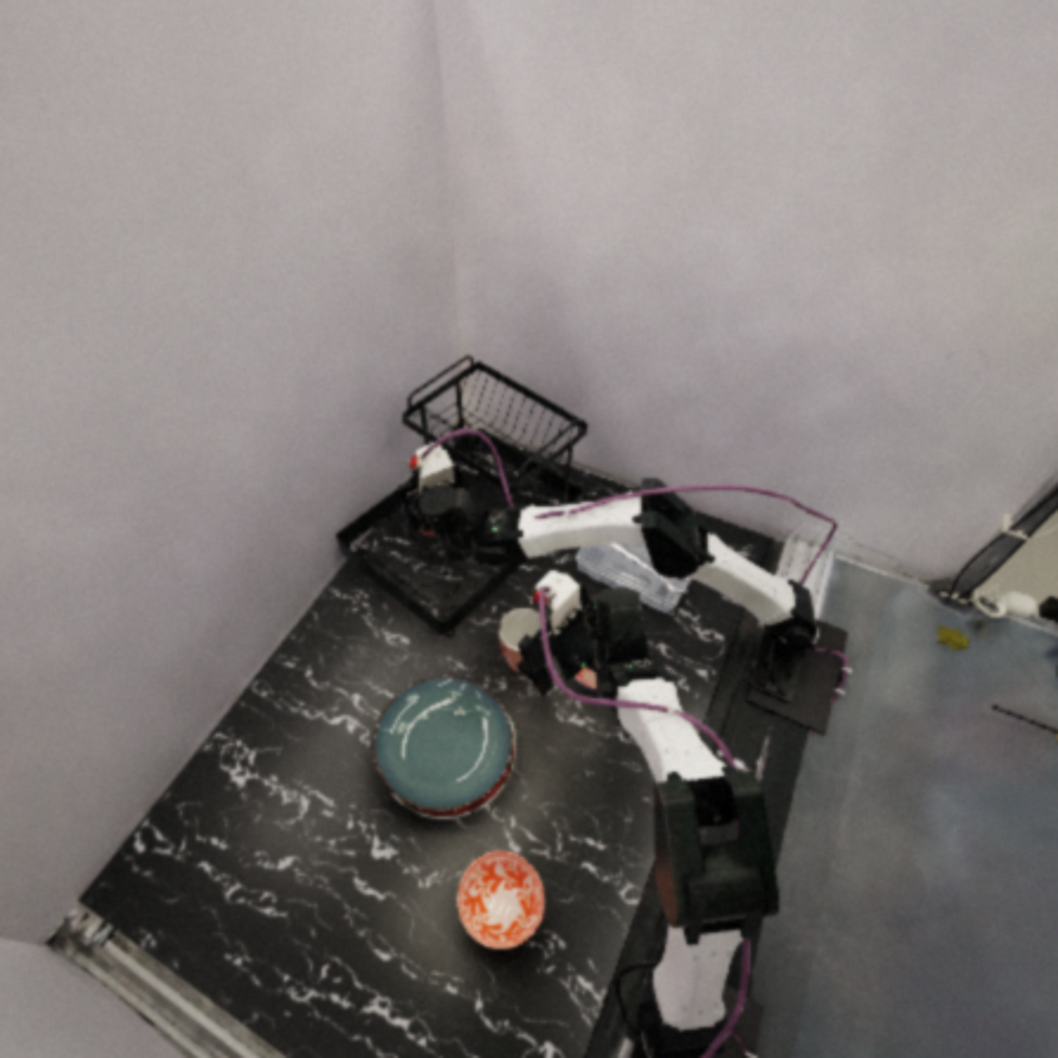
A gripper closing on the orange bowl at pixel [488, 917] needs an opening of about 116 mm.
The real-world width of the dark teal plate at pixel [424, 732] is close to 213 mm.
The orange bowl at pixel [488, 917] lies at roughly 872 mm from the camera.
The range from the camera to the dark teal plate at pixel [424, 732] is 1007 mm.
Straight-line distance, the dark teal plate at pixel [424, 732] to the black dish rack at pixel [557, 481]: 573 mm.
